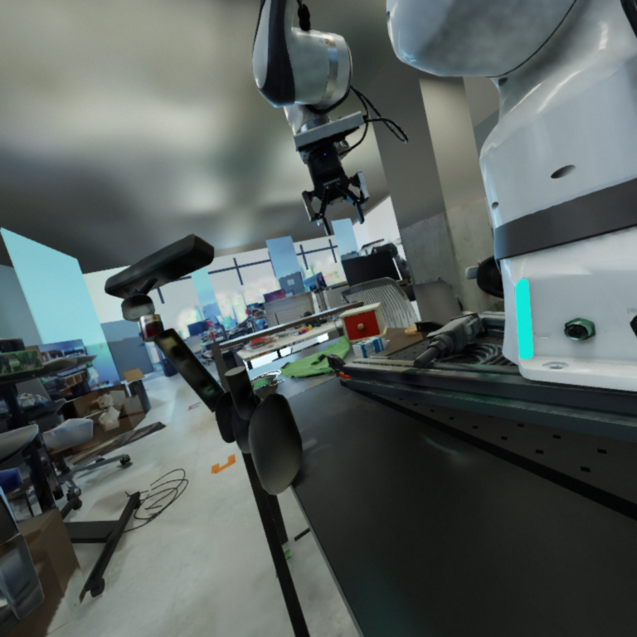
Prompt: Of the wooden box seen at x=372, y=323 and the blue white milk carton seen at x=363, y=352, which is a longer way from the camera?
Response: the wooden box

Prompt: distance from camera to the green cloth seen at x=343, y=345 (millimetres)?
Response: roughly 814 mm

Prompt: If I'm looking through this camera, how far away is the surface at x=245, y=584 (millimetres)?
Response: roughly 867 mm

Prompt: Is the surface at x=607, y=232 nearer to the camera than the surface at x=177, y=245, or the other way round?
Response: the surface at x=607, y=232

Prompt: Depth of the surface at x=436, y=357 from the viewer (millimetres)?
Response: roughly 331 mm

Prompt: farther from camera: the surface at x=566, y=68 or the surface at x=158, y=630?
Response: the surface at x=158, y=630

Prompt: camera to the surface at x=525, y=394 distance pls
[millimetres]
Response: roughly 216 mm

